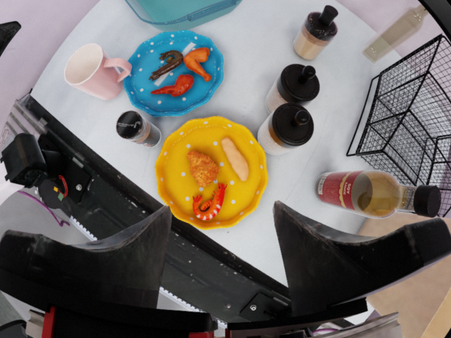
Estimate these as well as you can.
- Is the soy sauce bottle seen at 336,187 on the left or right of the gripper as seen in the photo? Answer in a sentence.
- In the photo, the soy sauce bottle seen at 336,187 is found to the right of the gripper.
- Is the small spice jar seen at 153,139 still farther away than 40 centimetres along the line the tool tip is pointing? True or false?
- false
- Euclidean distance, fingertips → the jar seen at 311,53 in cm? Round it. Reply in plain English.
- Distance from the fingertips to the jar seen at 311,53: 37 centimetres.
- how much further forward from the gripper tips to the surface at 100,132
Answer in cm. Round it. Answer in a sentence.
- The remaining forward travel before the fingers are even with the surface at 100,132 is 24 centimetres.
